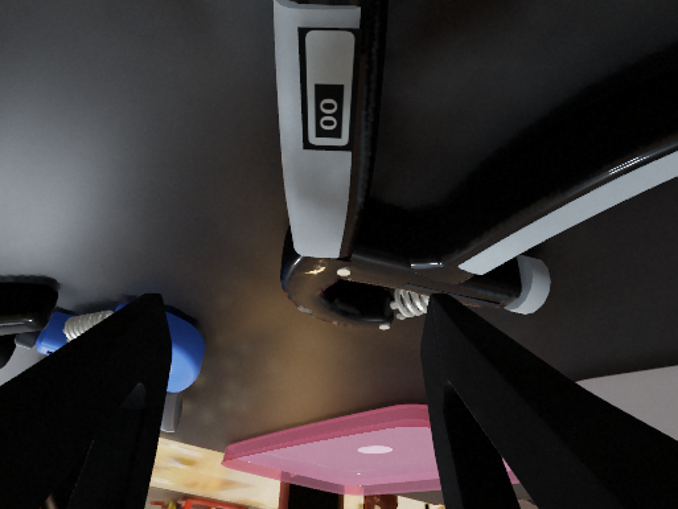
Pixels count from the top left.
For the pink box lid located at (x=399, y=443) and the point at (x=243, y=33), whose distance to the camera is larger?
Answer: The pink box lid located at (x=399, y=443)
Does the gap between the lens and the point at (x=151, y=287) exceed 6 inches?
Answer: Yes
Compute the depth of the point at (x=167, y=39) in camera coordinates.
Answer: About 4.7 inches
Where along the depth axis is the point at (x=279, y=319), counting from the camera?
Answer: About 9.7 inches
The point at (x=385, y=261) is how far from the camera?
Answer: About 6.2 inches
